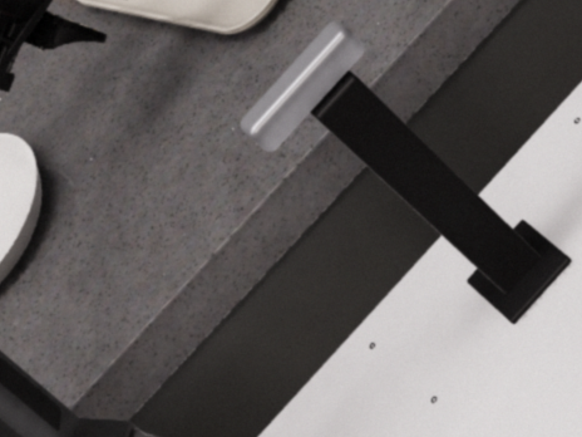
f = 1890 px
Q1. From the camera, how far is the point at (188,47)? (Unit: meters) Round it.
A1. 1.5

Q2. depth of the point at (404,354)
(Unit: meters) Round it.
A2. 1.3

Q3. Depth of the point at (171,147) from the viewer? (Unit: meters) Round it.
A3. 1.5

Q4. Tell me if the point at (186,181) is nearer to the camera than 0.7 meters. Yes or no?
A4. No.

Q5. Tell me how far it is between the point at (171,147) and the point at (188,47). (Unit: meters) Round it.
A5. 0.1

